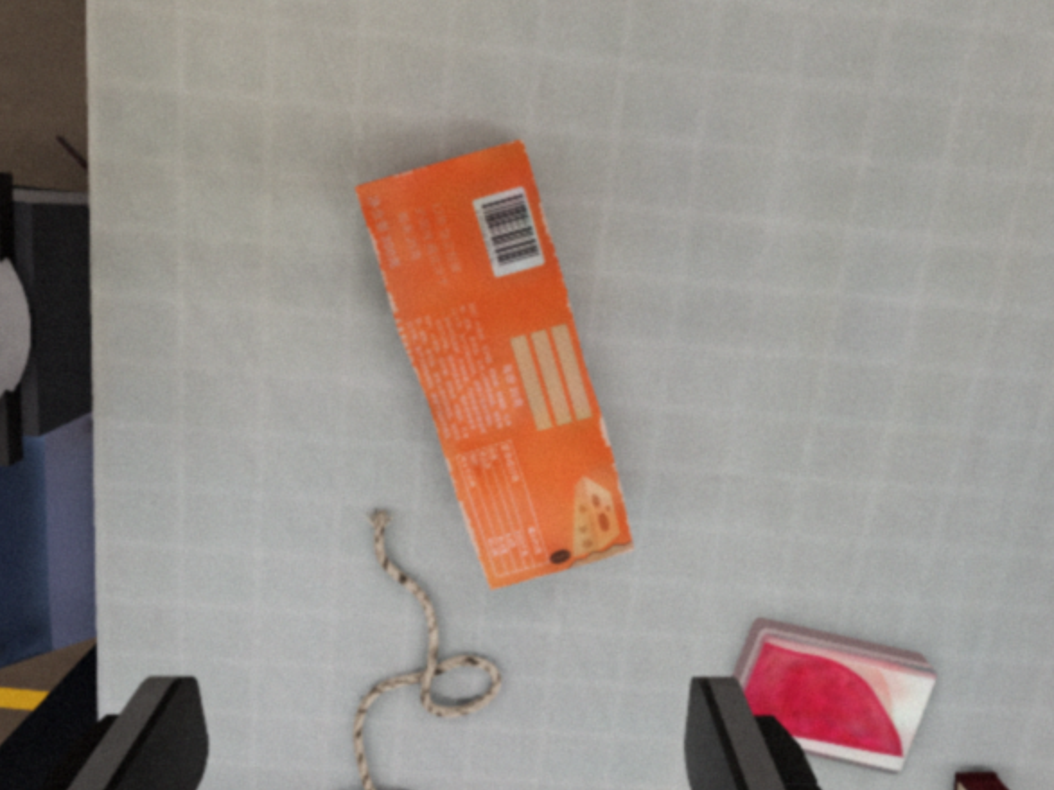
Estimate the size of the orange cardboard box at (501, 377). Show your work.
True size ≈ 22.5 cm
Edge pixels: (438, 161), (558, 572)
Size in the image = sqrt((558 - 438)^2 + (572 - 161)^2) = 428 px
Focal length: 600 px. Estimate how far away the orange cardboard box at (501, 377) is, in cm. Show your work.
Distance = focal length * true size / size in the image = 600 * 22.5 / 428 = 31.5 cm
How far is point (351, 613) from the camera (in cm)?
38.5
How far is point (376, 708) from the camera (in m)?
0.398
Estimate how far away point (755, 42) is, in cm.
32.9
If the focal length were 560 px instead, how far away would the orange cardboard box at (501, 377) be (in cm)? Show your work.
Distance = focal length * true size / size in the image = 560 * 22.5 / 428 = 29.4 cm
